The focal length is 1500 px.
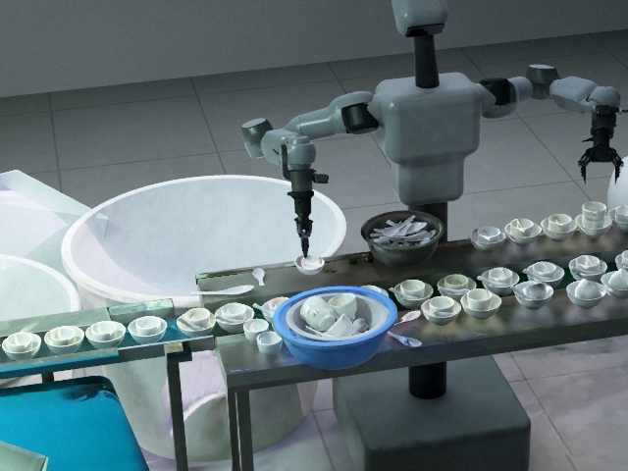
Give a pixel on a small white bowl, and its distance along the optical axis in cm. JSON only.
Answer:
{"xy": [311, 266], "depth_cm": 442.7}

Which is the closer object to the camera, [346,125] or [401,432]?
[346,125]

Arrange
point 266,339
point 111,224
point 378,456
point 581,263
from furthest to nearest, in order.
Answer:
point 111,224 → point 378,456 → point 581,263 → point 266,339

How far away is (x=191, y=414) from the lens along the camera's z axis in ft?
16.661

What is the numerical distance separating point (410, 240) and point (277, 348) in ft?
2.181

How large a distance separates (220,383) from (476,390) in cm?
87.3

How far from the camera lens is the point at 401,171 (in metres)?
4.657

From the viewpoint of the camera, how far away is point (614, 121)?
4595 millimetres

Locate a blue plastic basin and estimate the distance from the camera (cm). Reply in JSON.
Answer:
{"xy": [348, 354], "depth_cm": 398.4}

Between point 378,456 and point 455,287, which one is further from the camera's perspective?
point 378,456

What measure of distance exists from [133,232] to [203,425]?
0.819 m

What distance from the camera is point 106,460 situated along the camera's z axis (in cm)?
382.9

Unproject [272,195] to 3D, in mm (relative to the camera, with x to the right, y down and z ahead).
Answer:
(-154, -147, 5541)

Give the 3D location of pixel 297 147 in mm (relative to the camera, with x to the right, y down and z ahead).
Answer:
(-47, -255, 4348)

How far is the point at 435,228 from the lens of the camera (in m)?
4.600

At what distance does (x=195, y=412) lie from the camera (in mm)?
5073

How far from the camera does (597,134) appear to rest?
458.2cm

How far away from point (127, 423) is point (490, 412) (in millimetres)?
1463

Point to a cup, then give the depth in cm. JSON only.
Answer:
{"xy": [595, 210], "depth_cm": 468.6}

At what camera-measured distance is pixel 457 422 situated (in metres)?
4.939
